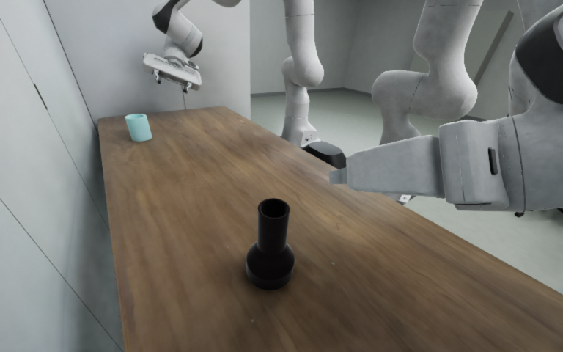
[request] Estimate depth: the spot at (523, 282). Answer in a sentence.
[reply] The camera is 0.372 m from the spot at (523, 282).
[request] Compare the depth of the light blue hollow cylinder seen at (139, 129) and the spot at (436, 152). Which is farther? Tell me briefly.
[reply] Looks like the light blue hollow cylinder seen at (139, 129).
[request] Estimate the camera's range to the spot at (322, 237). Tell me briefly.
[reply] 0.427 m, roughly.
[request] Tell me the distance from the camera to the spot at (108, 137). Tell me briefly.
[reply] 0.760 m.
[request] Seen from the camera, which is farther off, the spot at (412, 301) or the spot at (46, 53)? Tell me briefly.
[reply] The spot at (46, 53), I'd say.
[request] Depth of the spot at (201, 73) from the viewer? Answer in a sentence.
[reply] It's about 1.097 m away.
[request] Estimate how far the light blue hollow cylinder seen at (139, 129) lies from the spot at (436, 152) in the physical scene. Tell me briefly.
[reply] Estimated: 0.844 m.
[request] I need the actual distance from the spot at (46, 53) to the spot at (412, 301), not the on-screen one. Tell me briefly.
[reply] 1.118 m or so.
